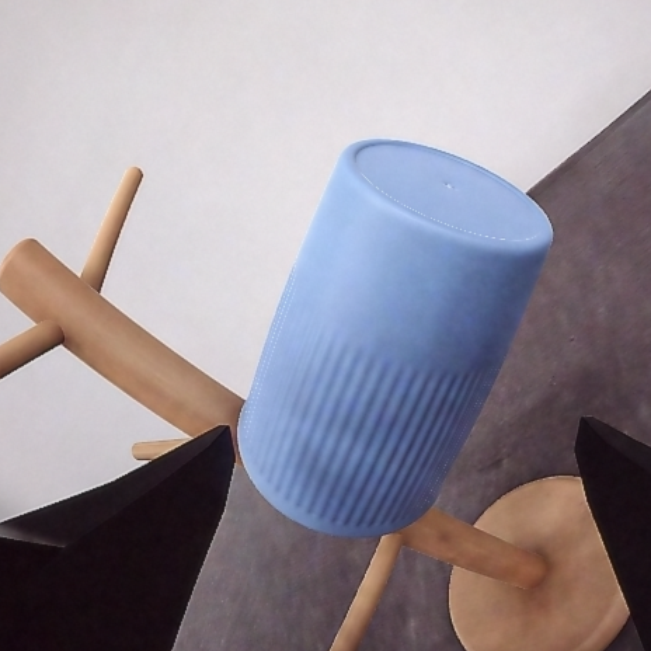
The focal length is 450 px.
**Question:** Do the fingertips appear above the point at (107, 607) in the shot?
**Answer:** yes

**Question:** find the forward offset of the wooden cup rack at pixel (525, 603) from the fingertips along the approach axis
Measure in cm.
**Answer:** 8 cm

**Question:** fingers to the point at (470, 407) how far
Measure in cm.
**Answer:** 2 cm

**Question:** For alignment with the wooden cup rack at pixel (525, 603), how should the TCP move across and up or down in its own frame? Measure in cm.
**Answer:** 8 cm right / 19 cm down

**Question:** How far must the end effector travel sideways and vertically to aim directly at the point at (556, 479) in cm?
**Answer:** 11 cm right / 14 cm down

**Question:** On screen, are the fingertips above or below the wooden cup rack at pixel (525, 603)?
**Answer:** above

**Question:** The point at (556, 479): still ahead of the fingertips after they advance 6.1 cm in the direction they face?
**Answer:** yes

